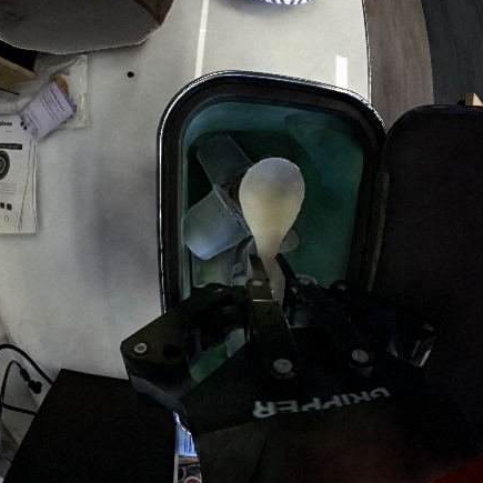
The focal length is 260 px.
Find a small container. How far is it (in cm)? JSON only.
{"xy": [209, 218], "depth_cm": 19.1}
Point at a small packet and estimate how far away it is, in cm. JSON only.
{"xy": [58, 103], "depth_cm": 25.8}
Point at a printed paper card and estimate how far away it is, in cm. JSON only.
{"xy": [7, 172], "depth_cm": 28.1}
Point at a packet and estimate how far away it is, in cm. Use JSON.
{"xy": [71, 77], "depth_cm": 25.3}
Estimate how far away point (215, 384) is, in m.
0.07
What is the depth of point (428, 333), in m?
0.08
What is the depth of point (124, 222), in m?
0.33
